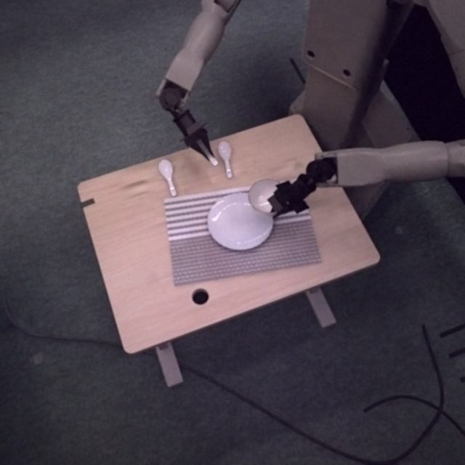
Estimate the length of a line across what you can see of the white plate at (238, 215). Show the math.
Actual size ≈ 19.9 cm
Edge pixels: (216, 201), (260, 243)
Size in pixels = √((260 − 216)² + (243 − 201)²) = 61 px
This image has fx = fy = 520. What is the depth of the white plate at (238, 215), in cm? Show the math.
Depth = focal length × actual size / size in pixels = 520 × 19.9 / 61 = 169.6 cm
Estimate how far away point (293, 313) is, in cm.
215.3
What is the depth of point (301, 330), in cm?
212.2
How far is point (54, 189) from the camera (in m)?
2.434
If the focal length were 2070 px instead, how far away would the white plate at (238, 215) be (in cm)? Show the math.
Depth = focal length × actual size / size in pixels = 2070 × 19.9 / 61 = 675.3 cm
